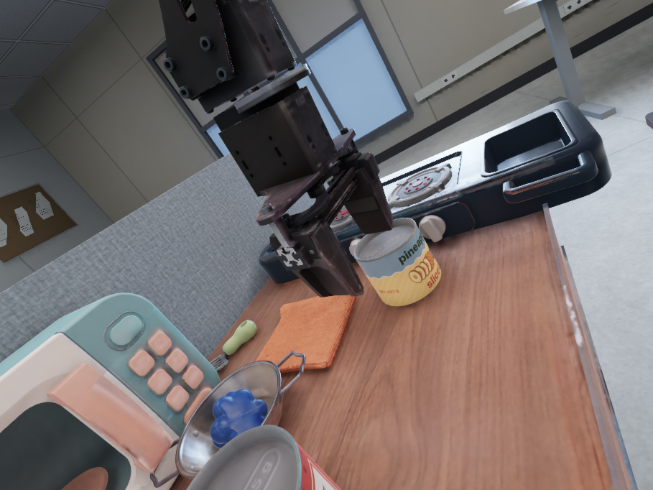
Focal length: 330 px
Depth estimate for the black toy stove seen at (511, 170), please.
303 mm.

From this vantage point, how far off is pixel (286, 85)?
142 mm.

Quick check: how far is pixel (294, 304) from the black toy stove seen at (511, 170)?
275 mm.

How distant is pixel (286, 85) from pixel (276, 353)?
274 mm.

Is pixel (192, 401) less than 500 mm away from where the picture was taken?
Yes.

